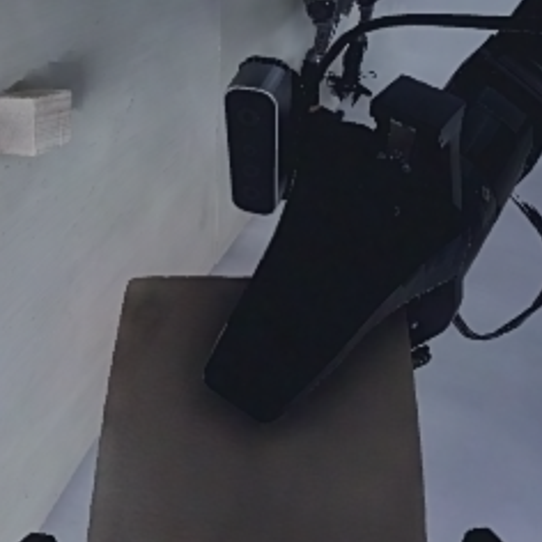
### Check the photo: how much farther is the striped grain wooden cube located at [26, 122] than the largest light wooden cube located at [177, 435]?
Around 250 millimeters.

### How far is the point at [26, 256] beyond the point at [311, 533] as seen from the camera?
Around 364 millimeters.

### Is distance camera to the point at [524, 161] smaller than 100 millimeters? Return a boolean.
False

### Quick one: depth of the point at [5, 226]?
Around 425 millimeters.

